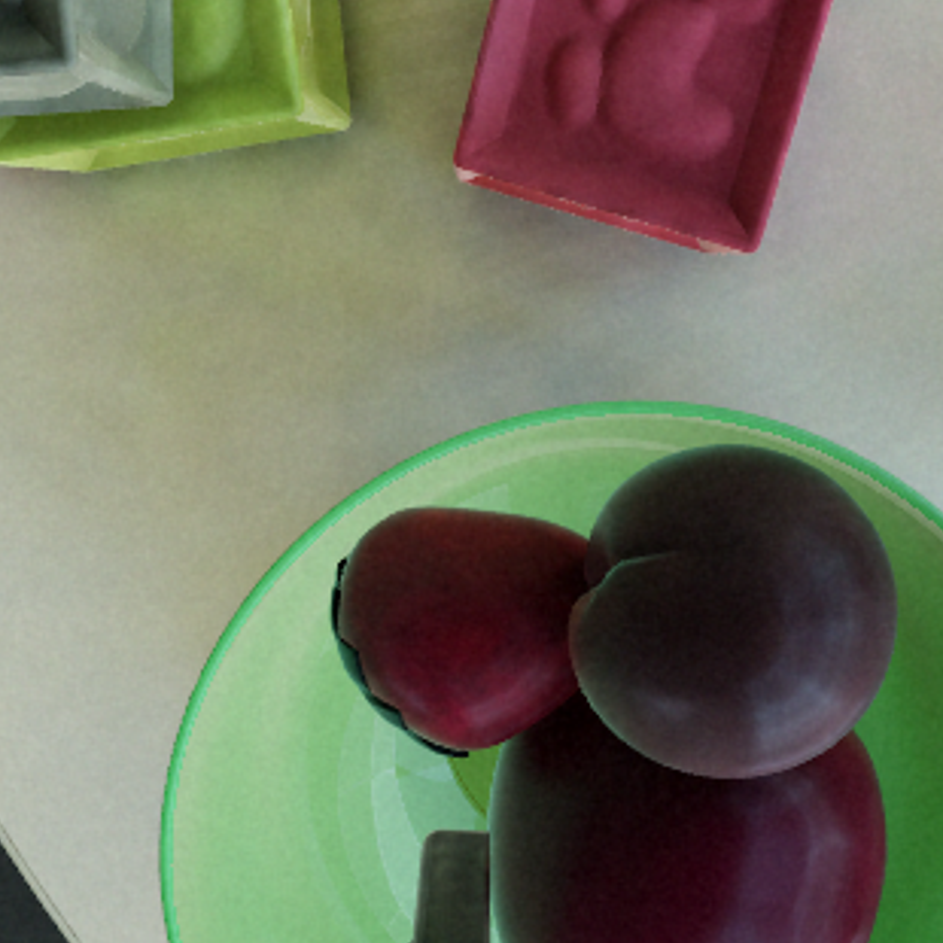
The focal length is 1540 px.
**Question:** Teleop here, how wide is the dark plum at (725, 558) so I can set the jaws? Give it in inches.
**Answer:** Around 2.0 inches.

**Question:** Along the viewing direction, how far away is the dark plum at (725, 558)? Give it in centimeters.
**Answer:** Around 22.6 centimeters.

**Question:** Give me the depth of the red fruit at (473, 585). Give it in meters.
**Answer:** Around 0.261 meters.

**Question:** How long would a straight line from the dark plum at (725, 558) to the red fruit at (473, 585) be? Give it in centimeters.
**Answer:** Around 5.1 centimeters.

